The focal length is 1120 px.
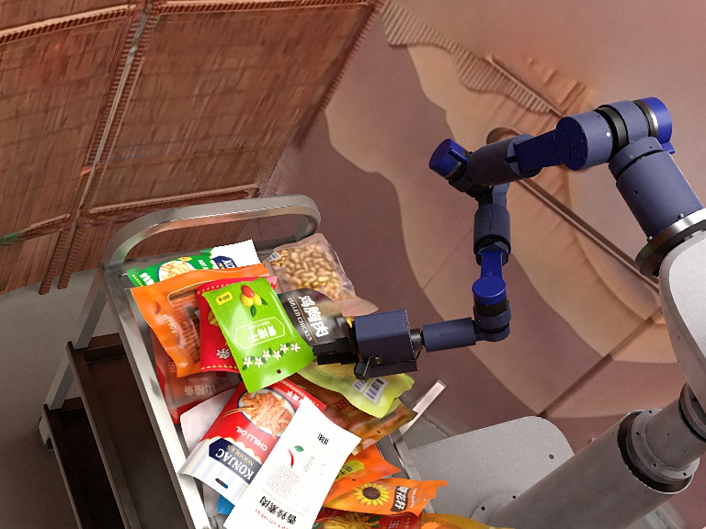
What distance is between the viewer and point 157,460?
2.094 metres

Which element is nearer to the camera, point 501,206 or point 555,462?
point 501,206

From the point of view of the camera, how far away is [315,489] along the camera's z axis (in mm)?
1796

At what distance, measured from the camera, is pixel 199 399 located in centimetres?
187.6

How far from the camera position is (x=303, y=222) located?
2070mm

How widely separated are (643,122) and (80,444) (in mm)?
1330

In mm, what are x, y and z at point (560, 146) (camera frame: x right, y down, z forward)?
(319, -182, 1716)

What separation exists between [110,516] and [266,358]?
2.207 feet

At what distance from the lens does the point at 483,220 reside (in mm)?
1940

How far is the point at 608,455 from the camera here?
1965mm

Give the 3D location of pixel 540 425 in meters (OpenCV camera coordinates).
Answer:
(0.429, 0.369, 2.551)

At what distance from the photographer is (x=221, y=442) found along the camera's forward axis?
1788 mm

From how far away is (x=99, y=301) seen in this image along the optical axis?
1.992 m

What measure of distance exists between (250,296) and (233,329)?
69mm

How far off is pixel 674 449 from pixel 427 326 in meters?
0.474

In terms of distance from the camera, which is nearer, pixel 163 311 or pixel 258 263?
pixel 163 311

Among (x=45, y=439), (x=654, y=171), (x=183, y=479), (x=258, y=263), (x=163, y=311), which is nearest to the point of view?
(x=654, y=171)
